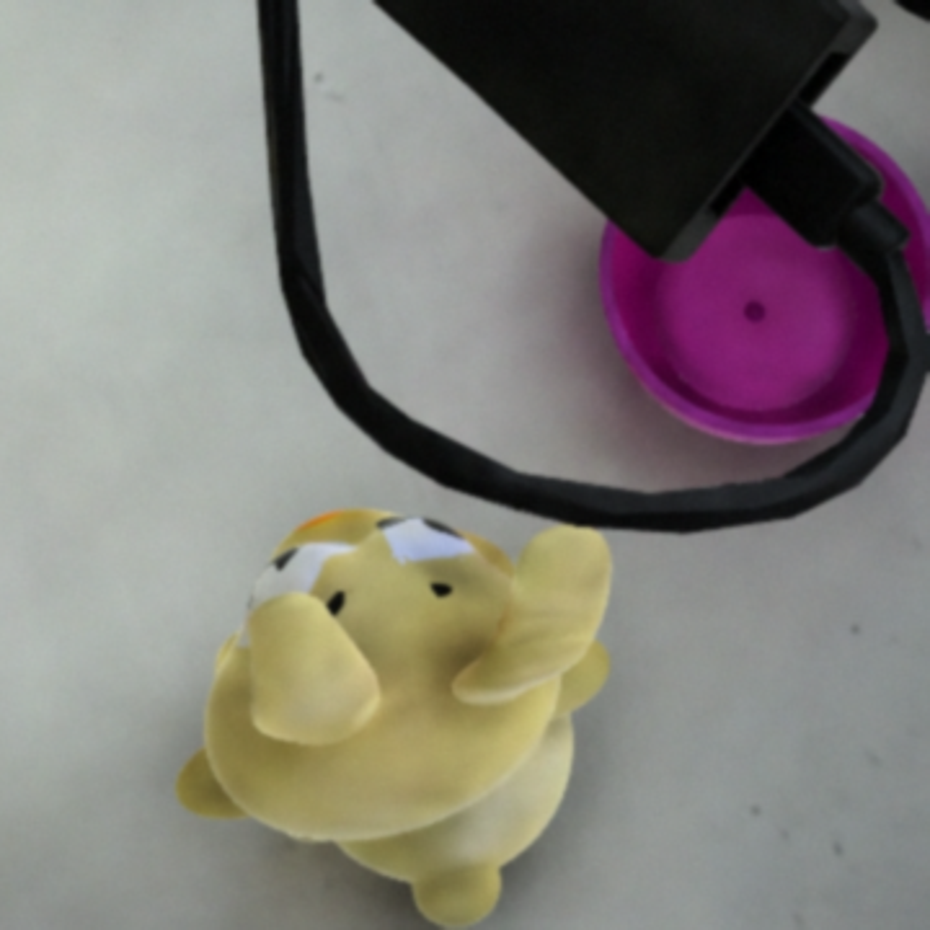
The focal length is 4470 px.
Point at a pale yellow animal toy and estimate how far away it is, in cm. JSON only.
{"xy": [329, 732], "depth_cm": 69.6}
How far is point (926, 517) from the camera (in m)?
0.799
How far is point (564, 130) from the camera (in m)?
0.538
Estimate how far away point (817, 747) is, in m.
0.793
